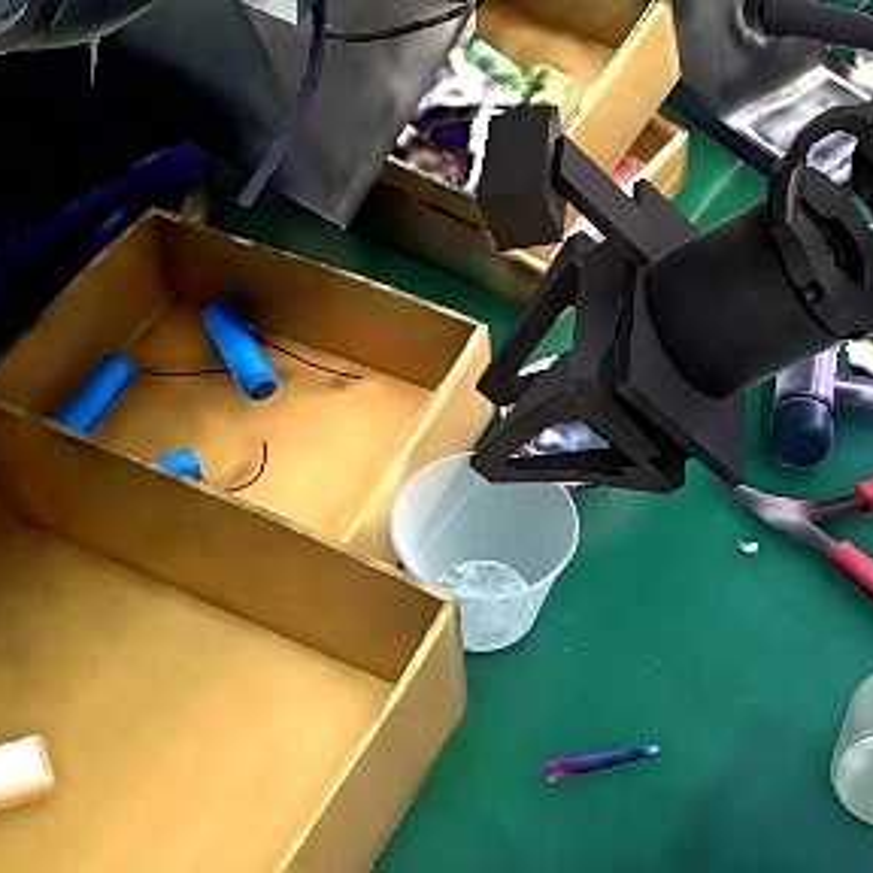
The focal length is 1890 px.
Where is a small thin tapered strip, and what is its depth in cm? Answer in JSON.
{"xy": [556, 771], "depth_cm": 74.9}
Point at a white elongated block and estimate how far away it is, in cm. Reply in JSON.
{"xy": [16, 759], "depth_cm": 71.2}
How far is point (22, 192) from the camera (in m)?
0.925
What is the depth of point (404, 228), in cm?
91.5
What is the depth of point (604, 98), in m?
0.908
